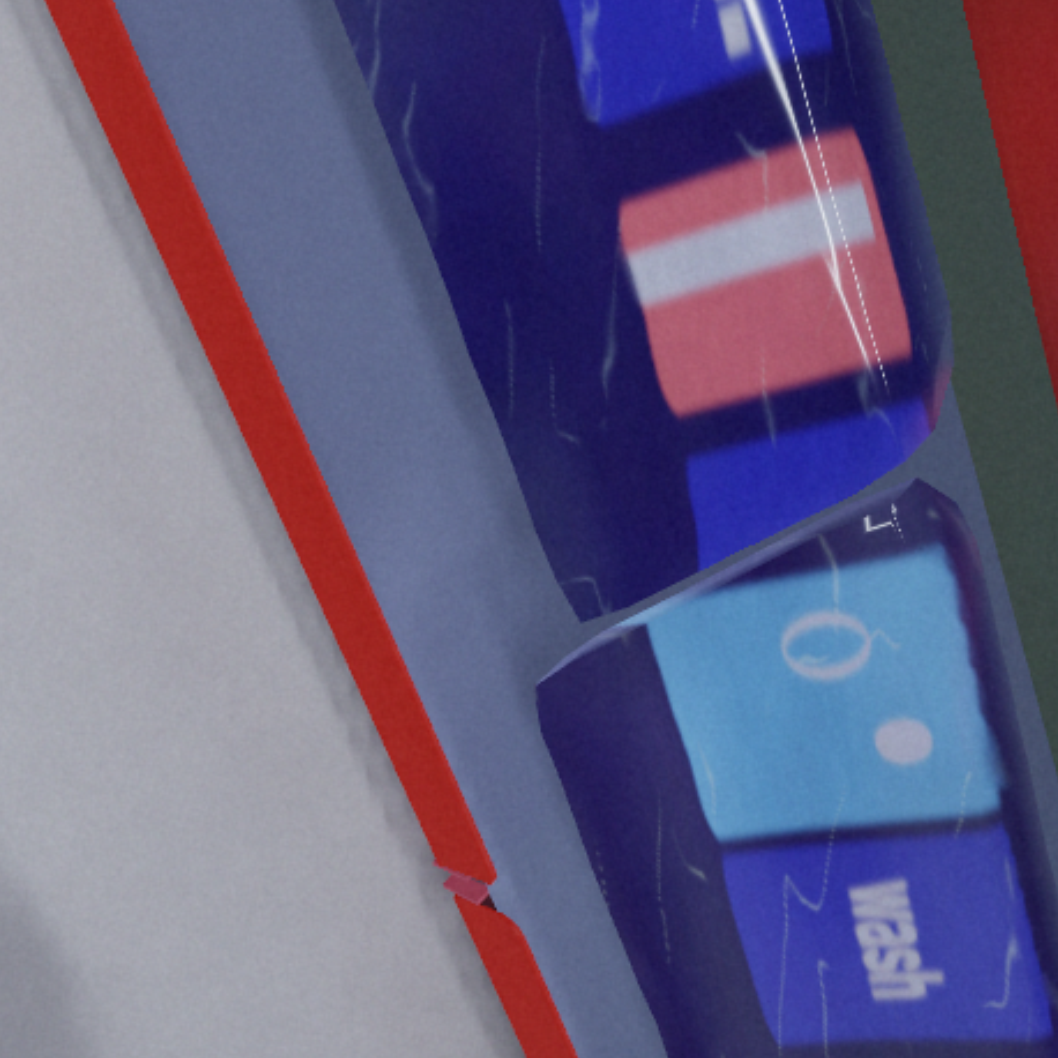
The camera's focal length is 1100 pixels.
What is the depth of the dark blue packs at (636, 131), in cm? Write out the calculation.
Real span ≈ 16.7 cm
Endpoints: (416, 209), (881, 46)
Span in pixels = sqrt((881 - 416)^2 + (209 - 46)^2) = 493 px
Depth = focal length * real span / span in pixels = 1100 * 16.7 / 493 = 37.3 cm
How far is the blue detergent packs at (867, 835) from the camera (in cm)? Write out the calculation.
Real span ≈ 19.8 cm
Endpoints: (605, 899), (1034, 795)
Span in pixels = sqrt((1034 - 605)^2 + (899 - 795)^2) = 441 px
Depth = focal length * real span / span in pixels = 1100 * 19.8 / 441 = 49.4 cm
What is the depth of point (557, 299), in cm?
38.7
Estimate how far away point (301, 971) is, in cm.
59.8
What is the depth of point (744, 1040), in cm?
55.1
